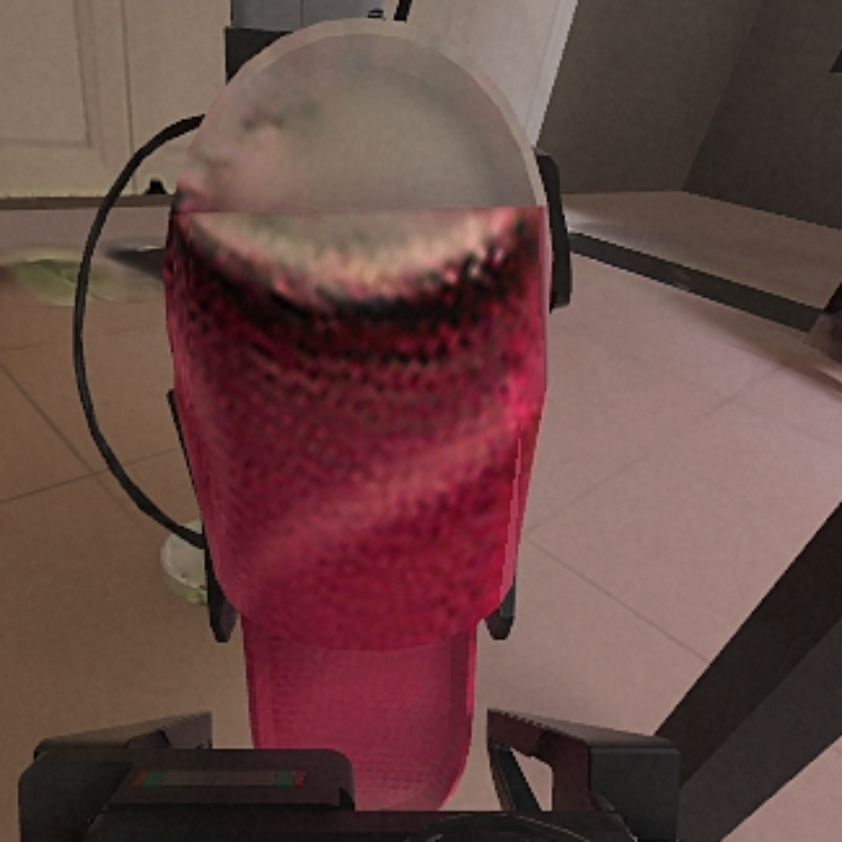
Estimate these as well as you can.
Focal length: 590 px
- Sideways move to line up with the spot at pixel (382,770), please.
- That's 1.1 cm to the right.
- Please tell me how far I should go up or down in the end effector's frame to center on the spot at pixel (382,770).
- It's 1.8 cm down.
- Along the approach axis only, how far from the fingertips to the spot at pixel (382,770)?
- 0.9 cm from the fingertips.
